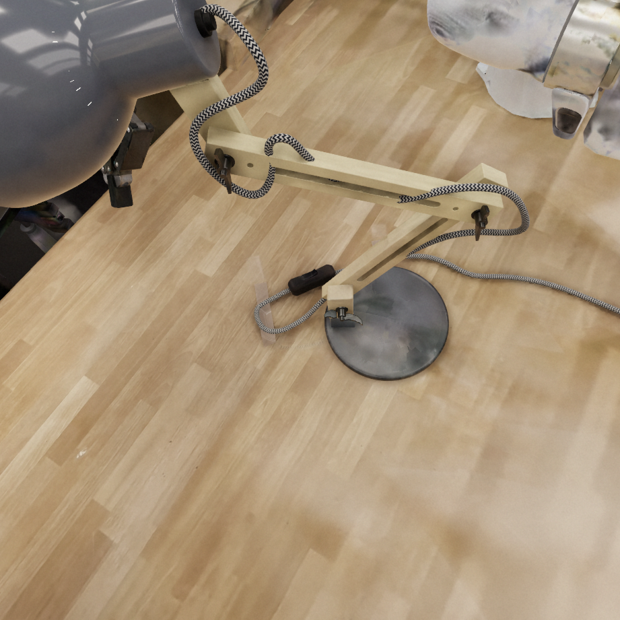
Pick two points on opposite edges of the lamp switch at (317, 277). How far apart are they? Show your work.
True size ≈ 6.1 cm
Edges: (289, 289), (334, 270)
Apparent size = √((334 - 289)² + (289 - 270)²) = 49 px
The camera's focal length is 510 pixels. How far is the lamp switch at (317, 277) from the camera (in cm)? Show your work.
Depth = focal length × true size / apparent size = 510 × 6.1 / 49 = 63.5 cm
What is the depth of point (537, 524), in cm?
50.2
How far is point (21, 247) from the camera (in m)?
1.62
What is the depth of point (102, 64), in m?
0.28
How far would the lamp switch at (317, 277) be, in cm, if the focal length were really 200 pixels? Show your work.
Depth = focal length × true size / apparent size = 200 × 6.1 / 49 = 24.9 cm
